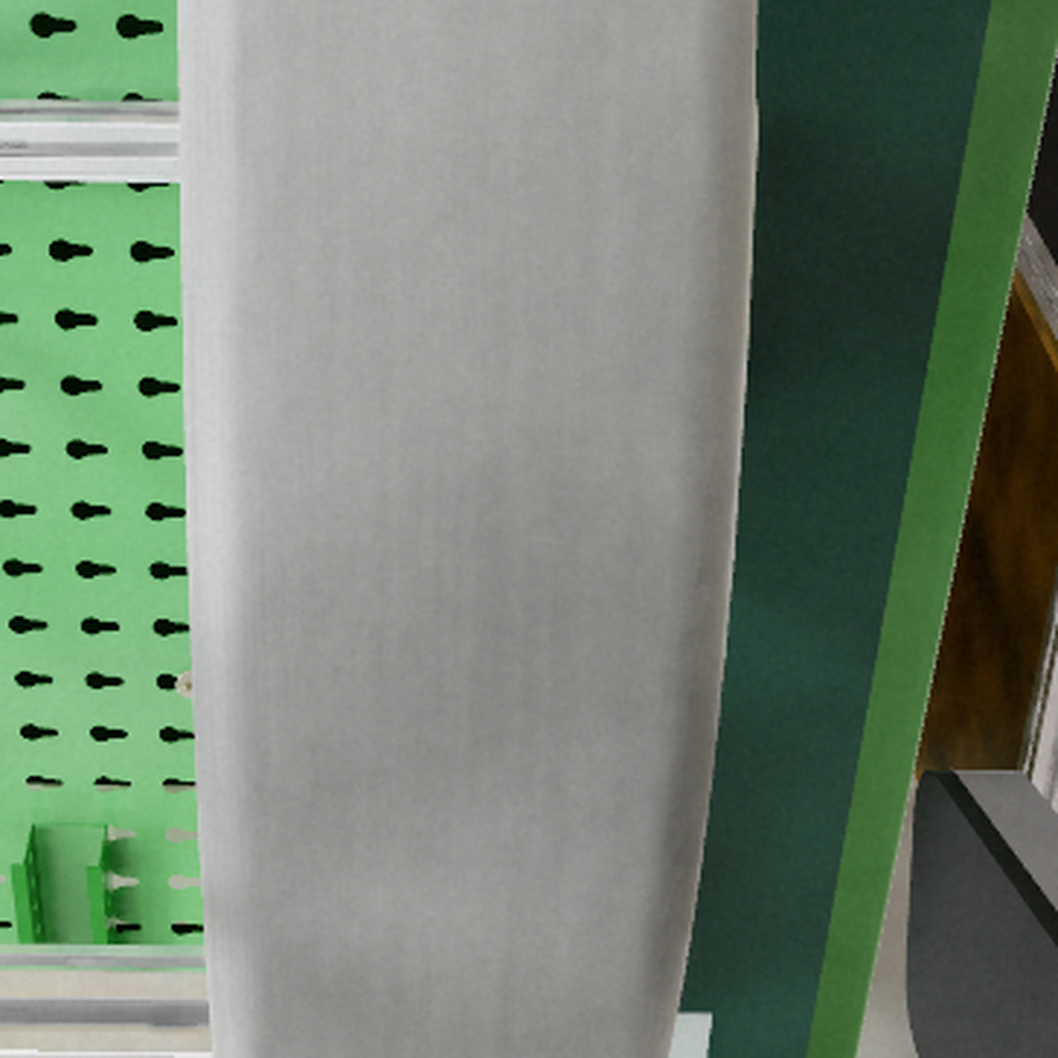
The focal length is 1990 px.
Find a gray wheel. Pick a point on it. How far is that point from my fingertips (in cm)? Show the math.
Where the fingertips would meet: at (433, 876), depth ≈ 15.1 cm
Gray wheel: at (434, 556), depth ≈ 12.5 cm
Forward = object depth - fingertip depth = 12.5 - 15.1 = -2.6 cm
Right of the fingertips ≈ 0.0 cm
Down from the fingertips ≈ -2.8 cm
Distance = sqrt(forward^2 + right^2 + down^2) = sqrt((-2.6)^2 + 0.0^2 + (-2.8)^2) = 3.8 cm
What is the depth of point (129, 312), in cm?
125.1
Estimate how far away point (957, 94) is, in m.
0.204
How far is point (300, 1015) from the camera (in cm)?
14.4
